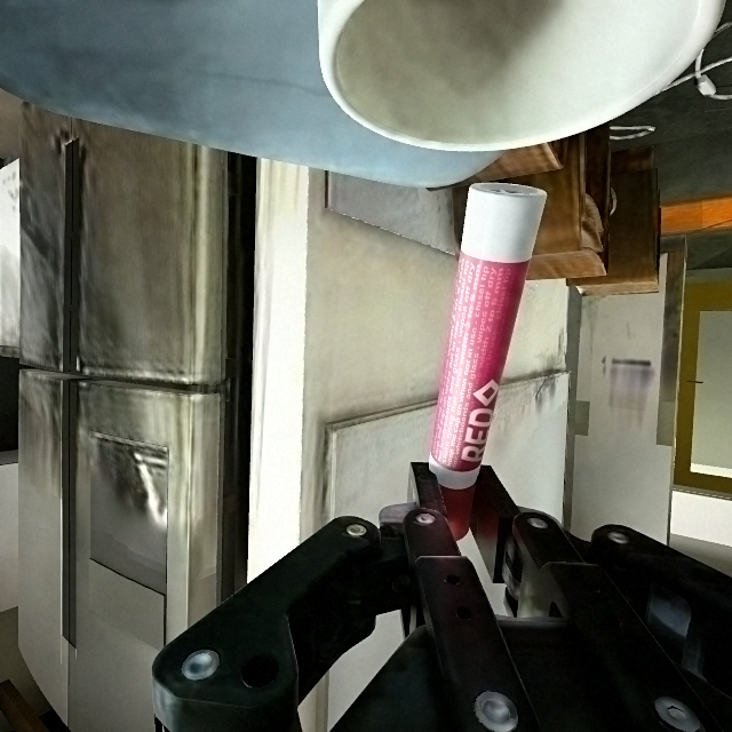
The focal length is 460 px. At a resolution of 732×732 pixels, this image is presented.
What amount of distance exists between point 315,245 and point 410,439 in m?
0.542

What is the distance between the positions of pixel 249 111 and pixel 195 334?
67.3 centimetres

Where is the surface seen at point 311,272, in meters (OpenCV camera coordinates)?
(-0.096, -0.165, 0.818)

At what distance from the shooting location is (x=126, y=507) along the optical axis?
3.299 ft

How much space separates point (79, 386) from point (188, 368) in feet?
1.332

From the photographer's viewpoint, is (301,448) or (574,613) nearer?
(574,613)

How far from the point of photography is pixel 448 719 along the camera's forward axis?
67mm

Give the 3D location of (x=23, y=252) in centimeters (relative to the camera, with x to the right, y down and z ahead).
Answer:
(-104.5, -34.7, 140.6)

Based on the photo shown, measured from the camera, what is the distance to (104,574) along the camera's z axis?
1.051 metres

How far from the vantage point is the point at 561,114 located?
0.142 meters

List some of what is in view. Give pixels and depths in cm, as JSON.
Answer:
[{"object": "pink marker", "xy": [482, 281], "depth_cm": 11.7}]

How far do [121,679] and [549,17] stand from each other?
1.345 meters

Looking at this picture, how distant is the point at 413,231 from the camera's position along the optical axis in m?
1.116

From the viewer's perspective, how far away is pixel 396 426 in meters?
1.072

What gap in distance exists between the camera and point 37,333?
129.9cm

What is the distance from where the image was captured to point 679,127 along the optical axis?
155.6 cm

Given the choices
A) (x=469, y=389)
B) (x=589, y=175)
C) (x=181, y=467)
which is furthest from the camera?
(x=589, y=175)

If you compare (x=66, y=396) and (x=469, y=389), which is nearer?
(x=469, y=389)
